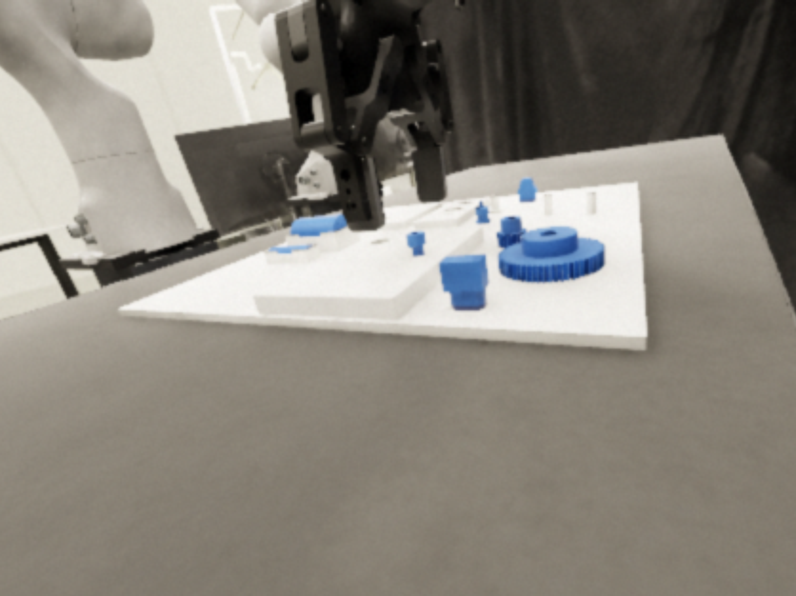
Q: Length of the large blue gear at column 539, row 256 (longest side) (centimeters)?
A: approximately 6.2 centimetres
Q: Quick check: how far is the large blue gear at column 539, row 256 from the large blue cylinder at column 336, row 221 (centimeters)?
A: approximately 22.1 centimetres
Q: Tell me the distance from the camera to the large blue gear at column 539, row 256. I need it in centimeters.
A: approximately 23.1 centimetres
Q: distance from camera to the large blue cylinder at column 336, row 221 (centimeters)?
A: approximately 38.5 centimetres
